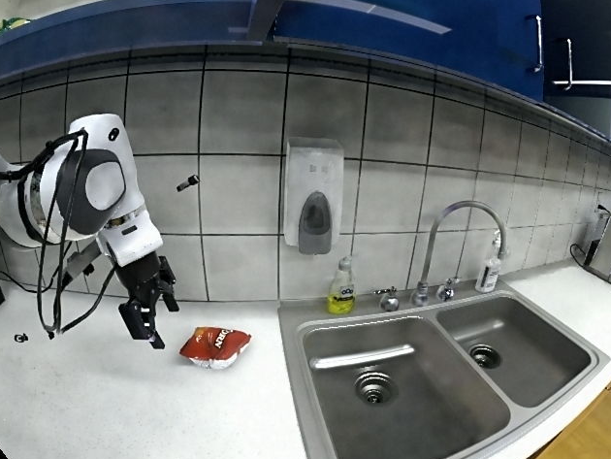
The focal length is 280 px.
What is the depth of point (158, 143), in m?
0.574
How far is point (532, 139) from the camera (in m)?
0.872
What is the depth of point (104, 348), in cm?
44.1
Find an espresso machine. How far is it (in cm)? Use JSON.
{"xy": [608, 235], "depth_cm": 89.6}
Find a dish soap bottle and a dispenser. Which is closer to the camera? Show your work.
Dish soap bottle: at (345, 288), depth ≈ 70.8 cm
Dispenser: at (316, 215), depth ≈ 61.1 cm
Compare the depths: 61.1 < 70.8
Closer to the camera: dispenser
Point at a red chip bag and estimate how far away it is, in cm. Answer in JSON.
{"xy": [221, 342], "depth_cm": 49.7}
